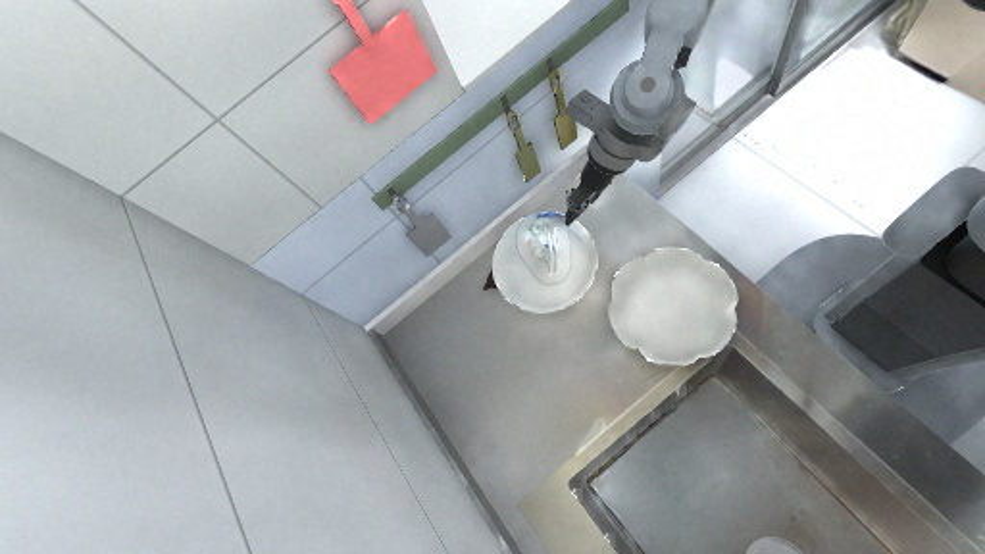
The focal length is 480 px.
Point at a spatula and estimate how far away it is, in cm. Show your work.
Position in the image: (376, 77)
Edges: (333, 77), (411, 17)
Size in the image = √((411 - 333)² + (77 - 17)²) = 98 px
Real size ≈ 11.0 cm
Depth = focal length · real size / size in the image = 480 · 11.0 / 98 = 53.9 cm
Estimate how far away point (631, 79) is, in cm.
59.0
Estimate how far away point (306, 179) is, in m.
0.619
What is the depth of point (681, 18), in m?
0.567
